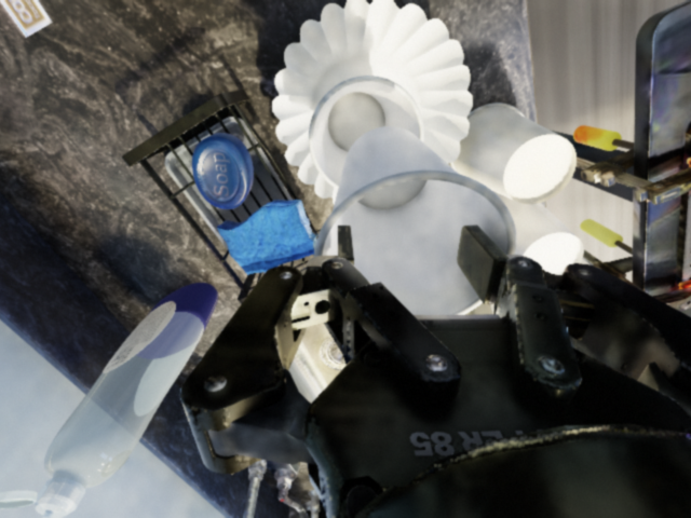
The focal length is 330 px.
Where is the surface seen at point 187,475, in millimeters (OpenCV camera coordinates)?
(-250, 342, 516)

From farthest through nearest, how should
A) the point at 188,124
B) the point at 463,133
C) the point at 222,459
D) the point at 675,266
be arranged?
the point at 675,266 > the point at 463,133 > the point at 188,124 > the point at 222,459

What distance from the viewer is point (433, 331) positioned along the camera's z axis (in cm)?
9.4

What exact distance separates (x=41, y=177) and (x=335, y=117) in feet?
1.162

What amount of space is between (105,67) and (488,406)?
0.439 metres

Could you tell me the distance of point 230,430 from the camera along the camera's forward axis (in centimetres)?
7.5

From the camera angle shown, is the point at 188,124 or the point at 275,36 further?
the point at 275,36

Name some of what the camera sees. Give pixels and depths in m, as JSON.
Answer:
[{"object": "dish soap bottle", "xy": [160, 332], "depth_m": 0.360}, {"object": "blue sponge", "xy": [278, 237], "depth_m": 0.350}, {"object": "black wire sponge rack", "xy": [216, 104], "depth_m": 0.267}]

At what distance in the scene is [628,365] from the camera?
0.331 ft

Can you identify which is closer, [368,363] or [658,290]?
[368,363]

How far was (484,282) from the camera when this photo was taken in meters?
0.140

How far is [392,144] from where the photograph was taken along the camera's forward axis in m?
0.177

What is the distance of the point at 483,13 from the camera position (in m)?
0.319

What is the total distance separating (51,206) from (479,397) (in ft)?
1.701

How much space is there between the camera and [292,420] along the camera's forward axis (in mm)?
74

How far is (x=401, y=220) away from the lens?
23.7 cm

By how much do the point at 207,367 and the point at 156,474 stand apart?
0.561m

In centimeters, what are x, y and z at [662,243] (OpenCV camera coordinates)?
(47.6, -2.3, 51.2)
